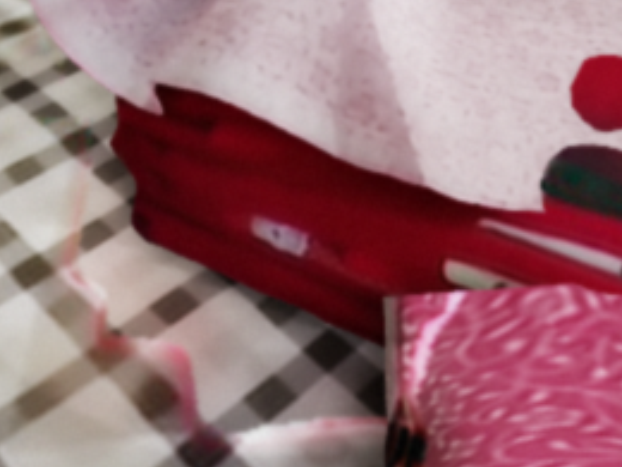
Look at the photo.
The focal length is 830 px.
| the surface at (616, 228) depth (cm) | 19.6 |
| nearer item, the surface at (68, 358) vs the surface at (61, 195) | surface at (68, 358) |
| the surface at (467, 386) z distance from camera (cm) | 18.8 |
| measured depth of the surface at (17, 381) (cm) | 22.9 |
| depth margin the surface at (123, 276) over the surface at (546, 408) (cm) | 6.9 |
